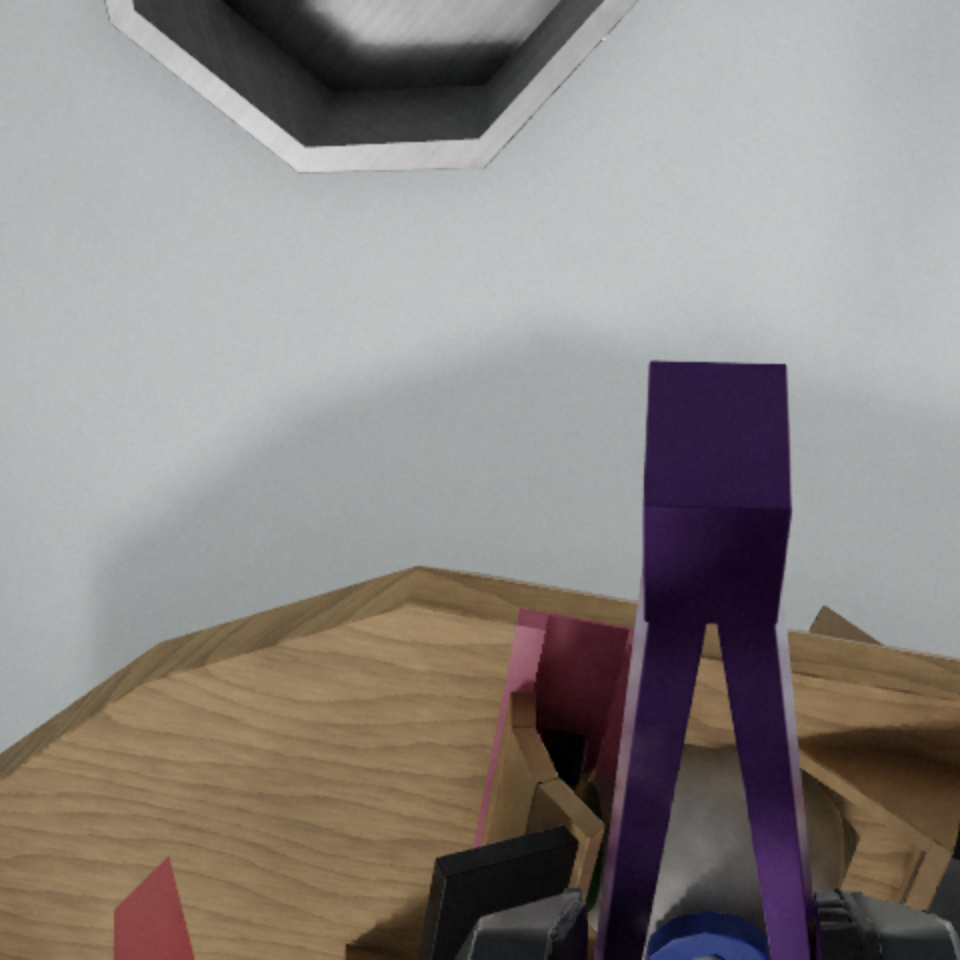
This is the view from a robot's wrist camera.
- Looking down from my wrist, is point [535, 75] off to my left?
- Yes.
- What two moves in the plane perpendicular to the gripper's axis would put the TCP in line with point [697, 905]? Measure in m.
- Move the gripper 0.001m to the left and 0.024m down.
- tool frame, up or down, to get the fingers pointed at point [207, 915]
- To aim directly at point [207, 915], the end effector must shift, in its own frame, down.
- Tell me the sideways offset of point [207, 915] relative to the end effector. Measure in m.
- From here, 0.078m to the left.
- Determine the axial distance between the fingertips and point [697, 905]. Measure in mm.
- 43mm ahead.
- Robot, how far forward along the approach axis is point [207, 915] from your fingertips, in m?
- Point [207, 915] is 0.067m ahead.
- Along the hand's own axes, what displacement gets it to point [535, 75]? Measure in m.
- The hand-frame displacement from the fingertips to point [535, 75] is 0.021m to the left, 0.088m up and 0.047m forward.
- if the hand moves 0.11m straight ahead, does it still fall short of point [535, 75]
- No.
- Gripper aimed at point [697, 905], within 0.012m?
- No.
